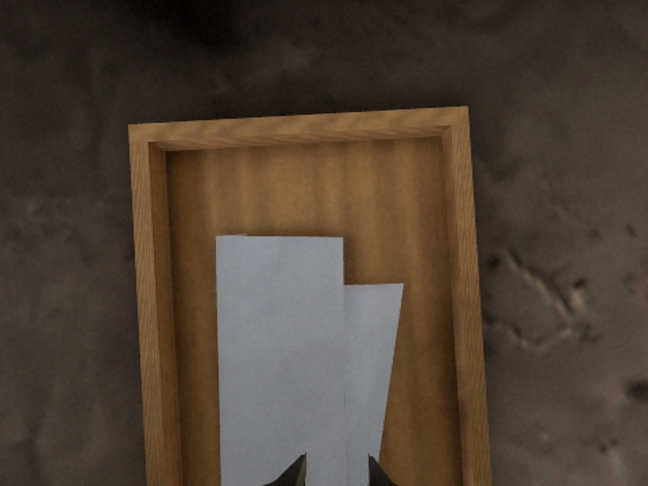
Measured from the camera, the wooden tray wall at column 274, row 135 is 178 millimetres away.
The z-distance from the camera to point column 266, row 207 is 193 millimetres.
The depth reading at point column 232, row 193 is 194 millimetres.
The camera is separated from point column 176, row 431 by 190 millimetres.
